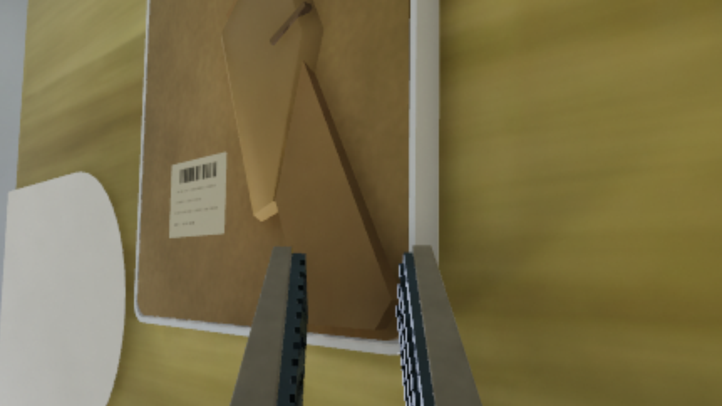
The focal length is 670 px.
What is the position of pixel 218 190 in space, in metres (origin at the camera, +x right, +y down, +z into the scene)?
(-0.052, -0.005, 0.247)

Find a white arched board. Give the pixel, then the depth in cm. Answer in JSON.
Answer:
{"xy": [57, 376], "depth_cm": 37.7}

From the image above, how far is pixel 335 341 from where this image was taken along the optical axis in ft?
0.63

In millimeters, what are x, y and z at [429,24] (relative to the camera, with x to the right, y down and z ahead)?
(18, -48, 184)

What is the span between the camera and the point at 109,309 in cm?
33.2

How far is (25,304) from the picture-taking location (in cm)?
42.9

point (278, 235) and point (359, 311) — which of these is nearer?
point (359, 311)

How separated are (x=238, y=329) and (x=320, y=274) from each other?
52mm

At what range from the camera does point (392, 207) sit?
0.18 meters

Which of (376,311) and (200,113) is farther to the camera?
(200,113)

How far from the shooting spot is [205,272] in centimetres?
24.9

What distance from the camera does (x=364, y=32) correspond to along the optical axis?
0.20m

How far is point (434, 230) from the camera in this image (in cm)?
17.9

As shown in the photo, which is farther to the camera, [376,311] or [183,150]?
[183,150]

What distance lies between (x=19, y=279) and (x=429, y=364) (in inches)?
15.89

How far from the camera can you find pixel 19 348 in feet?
1.42

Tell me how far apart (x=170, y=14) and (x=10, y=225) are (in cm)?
26.1
